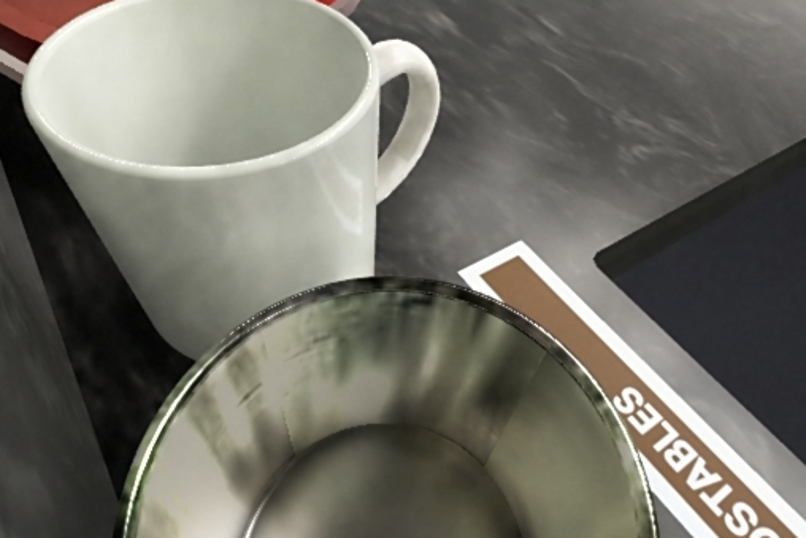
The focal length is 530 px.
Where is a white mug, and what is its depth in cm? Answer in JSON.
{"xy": [284, 183], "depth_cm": 11.0}
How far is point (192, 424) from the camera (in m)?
0.10
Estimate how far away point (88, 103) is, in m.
0.14
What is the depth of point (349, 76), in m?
0.15
